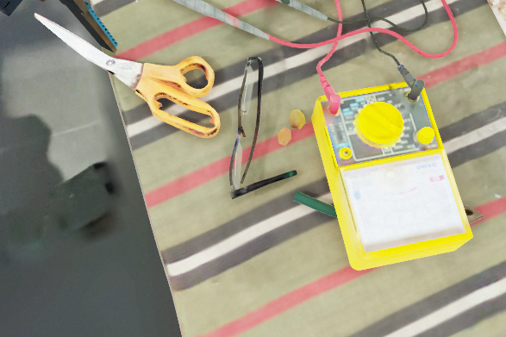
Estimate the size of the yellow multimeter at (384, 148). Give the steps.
Real size ≈ 16.0 cm
Endpoints: (368, 87), (413, 259)
Size in the image = sqrt((413 - 368)^2 + (259 - 87)^2) = 178 px
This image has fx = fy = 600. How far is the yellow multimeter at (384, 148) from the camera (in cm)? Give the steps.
Distance from the camera = focal length * real size / size in the image = 600 * 16.0 / 178 = 53.9 cm
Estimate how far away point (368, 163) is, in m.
0.512
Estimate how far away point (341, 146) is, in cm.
52.1
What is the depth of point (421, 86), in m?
0.515
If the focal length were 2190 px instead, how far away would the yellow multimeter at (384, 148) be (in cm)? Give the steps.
Distance from the camera = focal length * real size / size in the image = 2190 * 16.0 / 178 = 196.9 cm
